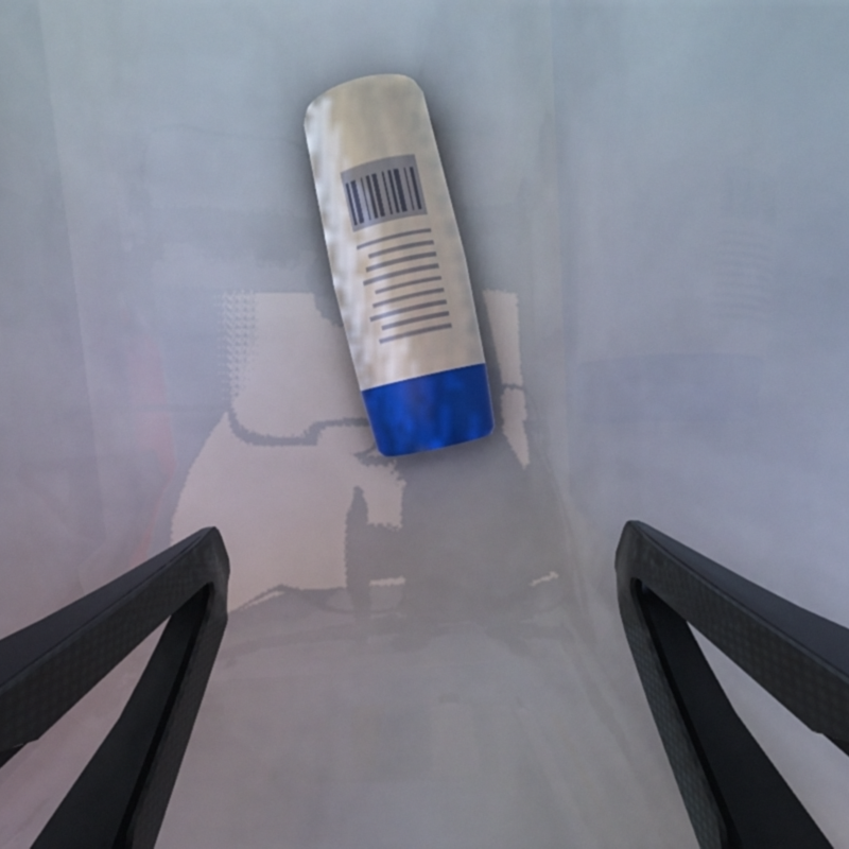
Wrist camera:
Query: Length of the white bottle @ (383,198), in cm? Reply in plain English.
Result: Maybe 15.0 cm.
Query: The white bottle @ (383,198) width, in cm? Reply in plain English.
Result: I'd say 5.7 cm.
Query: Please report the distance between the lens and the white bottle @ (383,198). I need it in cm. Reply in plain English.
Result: Maybe 16.4 cm.
